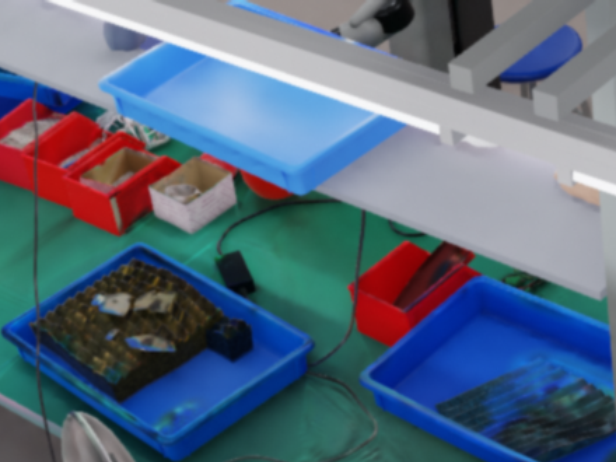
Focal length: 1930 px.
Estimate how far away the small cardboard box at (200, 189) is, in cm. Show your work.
Physical size ≈ 19.4 cm
Opposite edges: (158, 218), (229, 171)
Size in the image = √((229 - 158)² + (218 - 171)²) = 85 px
Distance = focal length · physical size / size in the image = 1930 · 19.4 / 85 = 440.5 cm
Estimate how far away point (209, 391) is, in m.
3.831
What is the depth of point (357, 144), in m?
3.522
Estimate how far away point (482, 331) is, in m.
3.838
